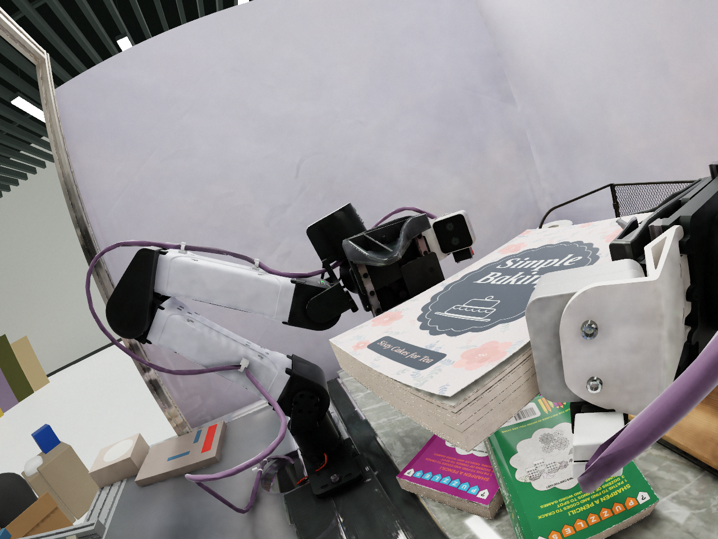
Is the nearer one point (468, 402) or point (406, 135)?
point (468, 402)

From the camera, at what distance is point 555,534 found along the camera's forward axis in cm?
23.3

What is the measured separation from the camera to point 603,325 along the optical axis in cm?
9.2

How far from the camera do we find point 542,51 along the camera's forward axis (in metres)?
0.706

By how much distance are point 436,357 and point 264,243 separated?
2.130 feet

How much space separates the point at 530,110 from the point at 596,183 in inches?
10.31

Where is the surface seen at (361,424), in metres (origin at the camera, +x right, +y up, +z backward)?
(0.004, -0.266, -0.600)

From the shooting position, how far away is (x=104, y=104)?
2.028 ft

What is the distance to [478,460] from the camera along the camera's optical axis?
0.371 metres

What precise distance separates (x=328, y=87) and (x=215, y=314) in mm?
551

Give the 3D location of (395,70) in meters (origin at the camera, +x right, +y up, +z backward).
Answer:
(0.085, 0.466, -0.780)

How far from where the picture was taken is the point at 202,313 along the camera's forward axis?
73.6 cm

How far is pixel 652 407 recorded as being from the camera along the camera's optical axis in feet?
0.121

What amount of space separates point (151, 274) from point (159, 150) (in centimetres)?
40.4

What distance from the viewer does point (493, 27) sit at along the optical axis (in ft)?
2.633

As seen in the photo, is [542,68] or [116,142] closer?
[116,142]

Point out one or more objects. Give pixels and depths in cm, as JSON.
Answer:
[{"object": "flat beige box", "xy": [162, 465], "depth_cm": 58.9}, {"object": "small beige box", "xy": [120, 460], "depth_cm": 59.1}]
